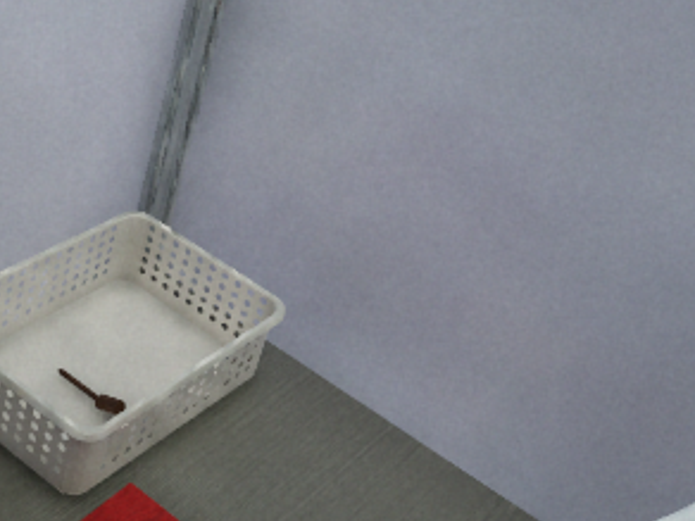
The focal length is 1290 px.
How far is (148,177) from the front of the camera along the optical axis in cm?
139.0

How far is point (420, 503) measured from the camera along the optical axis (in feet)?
4.035

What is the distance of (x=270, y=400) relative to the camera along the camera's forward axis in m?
1.286

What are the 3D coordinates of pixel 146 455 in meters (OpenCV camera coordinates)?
(-0.182, 0.177, 1.174)

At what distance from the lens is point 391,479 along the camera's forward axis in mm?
1245

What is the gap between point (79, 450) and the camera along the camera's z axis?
1.072 metres

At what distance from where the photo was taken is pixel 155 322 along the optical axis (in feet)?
4.370

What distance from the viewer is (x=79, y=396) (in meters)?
1.209

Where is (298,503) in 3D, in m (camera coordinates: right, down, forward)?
(-0.045, 0.217, 1.183)

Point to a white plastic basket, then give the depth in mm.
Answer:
(13, 381), 1073 mm

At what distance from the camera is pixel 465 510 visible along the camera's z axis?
1240 millimetres
